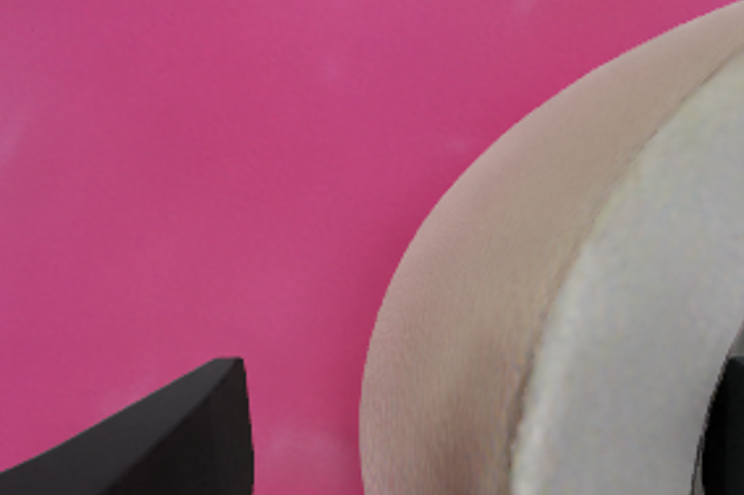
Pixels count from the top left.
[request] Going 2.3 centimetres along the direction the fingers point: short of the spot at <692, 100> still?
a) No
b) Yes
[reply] a) No
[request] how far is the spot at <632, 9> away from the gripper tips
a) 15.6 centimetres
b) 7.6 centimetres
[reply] a) 15.6 centimetres
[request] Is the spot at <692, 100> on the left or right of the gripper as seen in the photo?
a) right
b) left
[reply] a) right
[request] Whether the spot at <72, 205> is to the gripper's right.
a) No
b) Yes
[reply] a) No
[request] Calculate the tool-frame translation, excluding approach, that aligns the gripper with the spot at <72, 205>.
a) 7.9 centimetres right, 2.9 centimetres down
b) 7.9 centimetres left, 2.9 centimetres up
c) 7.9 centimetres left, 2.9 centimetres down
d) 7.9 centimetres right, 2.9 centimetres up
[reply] c) 7.9 centimetres left, 2.9 centimetres down
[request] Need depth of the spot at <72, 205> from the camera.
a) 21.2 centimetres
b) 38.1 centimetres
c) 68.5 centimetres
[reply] a) 21.2 centimetres
